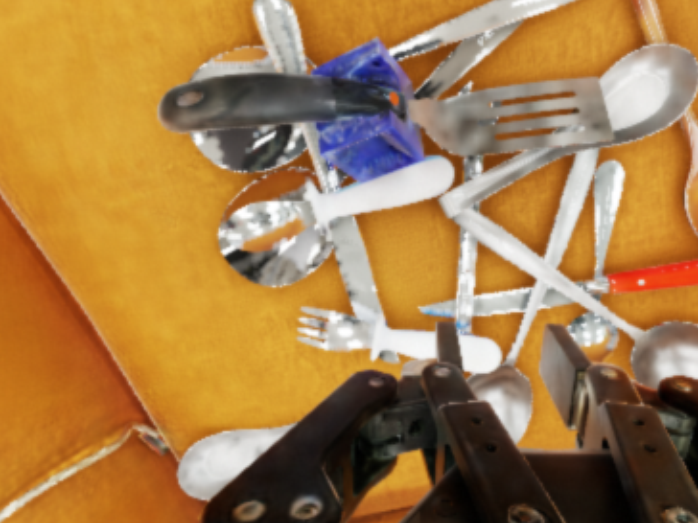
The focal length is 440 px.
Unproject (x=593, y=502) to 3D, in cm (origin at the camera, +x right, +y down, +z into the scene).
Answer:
(4.6, 4.6, 7.4)

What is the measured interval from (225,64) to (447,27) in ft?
0.393

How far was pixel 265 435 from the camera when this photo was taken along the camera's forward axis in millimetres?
349

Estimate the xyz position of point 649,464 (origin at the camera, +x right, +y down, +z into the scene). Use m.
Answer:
(0.057, 0.038, 0.072)

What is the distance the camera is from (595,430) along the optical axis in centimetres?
9.9

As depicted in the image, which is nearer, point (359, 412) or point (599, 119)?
point (359, 412)

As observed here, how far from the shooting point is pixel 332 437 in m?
0.095

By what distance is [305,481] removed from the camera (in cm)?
8.3

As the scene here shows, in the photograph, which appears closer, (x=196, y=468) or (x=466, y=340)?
(x=466, y=340)

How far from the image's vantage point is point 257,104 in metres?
0.213

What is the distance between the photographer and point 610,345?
0.276 meters

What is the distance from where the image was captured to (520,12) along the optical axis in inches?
8.91

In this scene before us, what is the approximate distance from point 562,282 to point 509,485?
0.218m

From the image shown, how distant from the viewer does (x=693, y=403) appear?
0.097 m

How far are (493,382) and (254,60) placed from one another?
0.832 feet

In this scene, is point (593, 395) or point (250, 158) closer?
point (593, 395)
